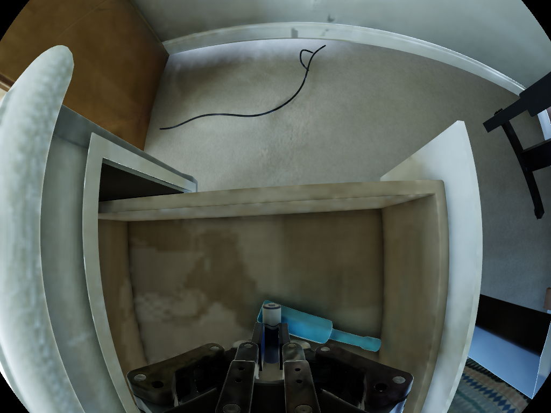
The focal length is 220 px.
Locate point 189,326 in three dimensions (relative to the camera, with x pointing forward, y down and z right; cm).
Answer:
(18.5, 11.9, -8.5)

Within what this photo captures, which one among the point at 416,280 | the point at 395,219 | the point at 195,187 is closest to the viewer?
the point at 416,280

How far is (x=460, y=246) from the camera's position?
0.086 m

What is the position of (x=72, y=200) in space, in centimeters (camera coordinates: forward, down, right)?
(8.5, -0.3, -11.0)

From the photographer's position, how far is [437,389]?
76 mm

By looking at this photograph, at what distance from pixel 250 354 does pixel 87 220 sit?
0.111m

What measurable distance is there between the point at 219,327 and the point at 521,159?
4.728 ft

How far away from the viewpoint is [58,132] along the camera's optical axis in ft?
0.229

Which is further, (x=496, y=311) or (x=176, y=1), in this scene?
(x=176, y=1)

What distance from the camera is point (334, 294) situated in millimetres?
178

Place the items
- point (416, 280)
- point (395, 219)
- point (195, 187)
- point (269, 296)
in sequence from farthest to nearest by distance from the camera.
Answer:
point (195, 187) > point (269, 296) > point (395, 219) > point (416, 280)

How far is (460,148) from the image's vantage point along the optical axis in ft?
0.266

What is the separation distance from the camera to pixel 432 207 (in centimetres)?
10.3

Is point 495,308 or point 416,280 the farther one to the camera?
point 495,308

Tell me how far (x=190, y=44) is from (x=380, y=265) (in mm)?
1138

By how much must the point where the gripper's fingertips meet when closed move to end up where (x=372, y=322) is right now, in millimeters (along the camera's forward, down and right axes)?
(20, 9, 92)

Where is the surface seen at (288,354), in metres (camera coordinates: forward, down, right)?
(0.101, 0.079, 0.007)

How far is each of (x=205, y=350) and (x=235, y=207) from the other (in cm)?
8.3

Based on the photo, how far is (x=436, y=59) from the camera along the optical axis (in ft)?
2.395

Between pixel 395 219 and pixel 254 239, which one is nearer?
pixel 395 219

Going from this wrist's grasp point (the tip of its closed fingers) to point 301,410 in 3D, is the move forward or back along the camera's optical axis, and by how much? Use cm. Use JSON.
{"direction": "back", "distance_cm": 9.8}

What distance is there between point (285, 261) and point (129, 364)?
0.205 m

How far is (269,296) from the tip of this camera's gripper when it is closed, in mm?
36

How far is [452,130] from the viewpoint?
85 millimetres

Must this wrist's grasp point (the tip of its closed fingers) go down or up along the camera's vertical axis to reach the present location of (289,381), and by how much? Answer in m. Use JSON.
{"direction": "up", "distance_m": 0.026}

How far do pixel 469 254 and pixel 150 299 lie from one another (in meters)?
0.262

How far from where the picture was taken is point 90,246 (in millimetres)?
86
